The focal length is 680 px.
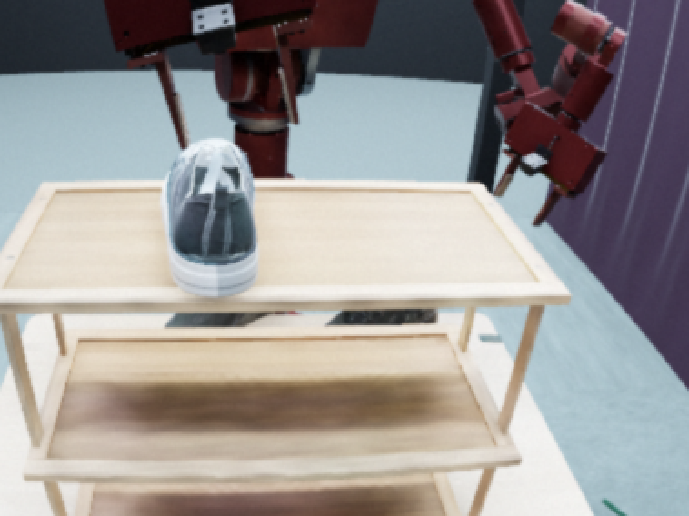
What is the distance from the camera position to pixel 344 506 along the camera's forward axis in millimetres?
778

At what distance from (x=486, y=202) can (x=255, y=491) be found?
0.438 metres

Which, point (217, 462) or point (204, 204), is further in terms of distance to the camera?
point (217, 462)

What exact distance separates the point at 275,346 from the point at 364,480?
0.220 metres

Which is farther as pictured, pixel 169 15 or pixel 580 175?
pixel 580 175

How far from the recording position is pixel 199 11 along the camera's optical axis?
42.6cm

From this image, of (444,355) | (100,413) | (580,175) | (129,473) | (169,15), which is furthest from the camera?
(580,175)

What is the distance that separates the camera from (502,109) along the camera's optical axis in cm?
115.8

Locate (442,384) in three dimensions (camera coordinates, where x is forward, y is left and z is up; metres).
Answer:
(0.710, -0.105, -0.135)

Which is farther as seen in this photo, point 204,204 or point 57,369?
point 57,369

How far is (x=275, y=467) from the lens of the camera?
58.0cm

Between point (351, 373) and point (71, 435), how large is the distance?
29.7 centimetres

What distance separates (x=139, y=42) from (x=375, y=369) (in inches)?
17.06

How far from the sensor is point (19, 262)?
0.511 metres

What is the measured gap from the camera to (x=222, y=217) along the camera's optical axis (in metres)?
0.454

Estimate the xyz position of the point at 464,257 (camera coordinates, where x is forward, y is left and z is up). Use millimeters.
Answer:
(573, -103, 1)

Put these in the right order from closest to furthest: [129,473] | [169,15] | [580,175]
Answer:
[169,15] → [129,473] → [580,175]

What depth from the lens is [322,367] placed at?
2.362 ft

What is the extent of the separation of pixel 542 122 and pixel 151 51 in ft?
2.227

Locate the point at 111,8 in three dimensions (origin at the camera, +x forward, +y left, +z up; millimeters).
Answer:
(419, 157, 170)

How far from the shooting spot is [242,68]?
1.079m

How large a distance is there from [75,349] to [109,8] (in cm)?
41.3

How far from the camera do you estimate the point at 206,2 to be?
426 millimetres
